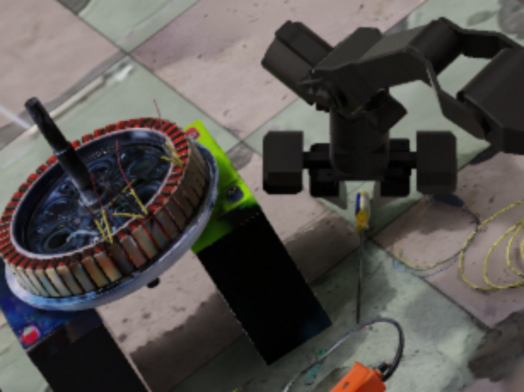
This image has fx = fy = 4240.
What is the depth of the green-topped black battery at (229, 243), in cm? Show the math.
Actual size ≈ 7.6 cm
Edge pixels: (200, 263), (267, 220)
Size in the image = √((267 - 200)² + (263 - 220)²) = 80 px
Depth = focal length × actual size / size in the image = 4240 × 7.6 / 80 = 402.8 cm
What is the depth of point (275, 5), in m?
4.582
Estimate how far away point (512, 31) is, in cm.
431.0
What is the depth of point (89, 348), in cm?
398.4
